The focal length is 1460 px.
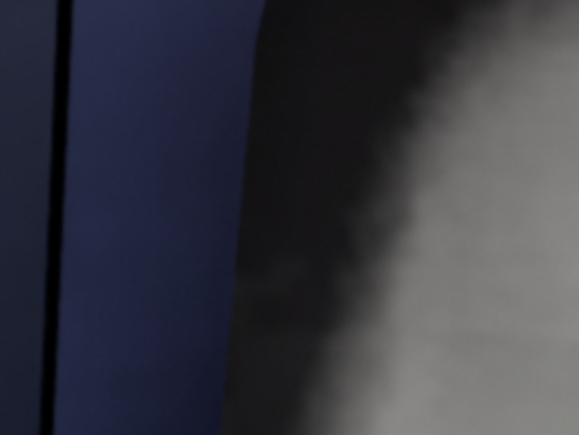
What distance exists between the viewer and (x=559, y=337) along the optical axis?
132 millimetres

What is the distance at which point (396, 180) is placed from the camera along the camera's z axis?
130mm

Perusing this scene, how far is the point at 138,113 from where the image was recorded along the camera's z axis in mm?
62

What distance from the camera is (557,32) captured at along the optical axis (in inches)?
4.88

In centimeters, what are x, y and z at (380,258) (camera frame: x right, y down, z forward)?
(0.8, 0.4, 13.3)

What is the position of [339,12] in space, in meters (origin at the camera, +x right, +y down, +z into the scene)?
(0.004, -0.018, 0.126)

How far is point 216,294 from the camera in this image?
66 millimetres

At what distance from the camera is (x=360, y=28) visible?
4.98 inches

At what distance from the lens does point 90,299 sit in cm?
6.4

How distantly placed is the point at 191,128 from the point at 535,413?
3.14 inches

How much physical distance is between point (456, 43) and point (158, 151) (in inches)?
2.63

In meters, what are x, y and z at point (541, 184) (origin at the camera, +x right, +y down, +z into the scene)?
(0.022, -0.003, 0.128)

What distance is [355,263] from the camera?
0.134 meters

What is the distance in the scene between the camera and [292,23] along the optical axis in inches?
5.02
